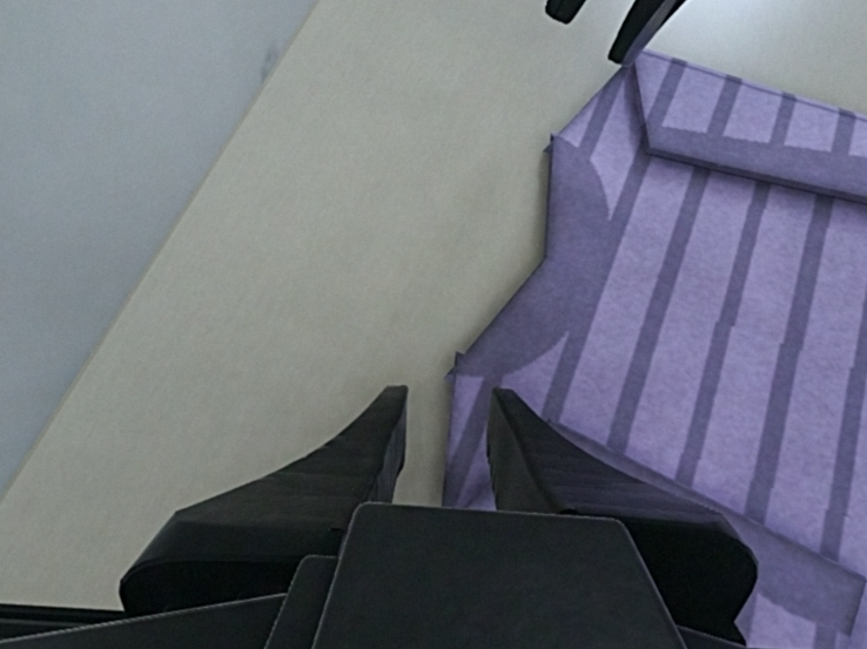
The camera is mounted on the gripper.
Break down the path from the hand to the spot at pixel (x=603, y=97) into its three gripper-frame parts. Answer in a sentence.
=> In the end effector's own frame, reaching the spot at pixel (x=603, y=97) takes a move of 2.8 in right, 4.1 in up and 4.5 in forward.
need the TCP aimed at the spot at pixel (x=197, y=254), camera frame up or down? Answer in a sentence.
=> For pointing at the spot at pixel (x=197, y=254), the required shift in the wrist image is up.
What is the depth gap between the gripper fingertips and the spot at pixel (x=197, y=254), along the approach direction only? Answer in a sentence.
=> Along where the gripper points, the separation between its tips and the spot at pixel (x=197, y=254) is 2.7 in.
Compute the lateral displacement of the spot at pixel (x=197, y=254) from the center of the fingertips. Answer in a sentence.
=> The left/right gap between the gripper fingers and the spot at pixel (x=197, y=254) measures 4.6 in left.
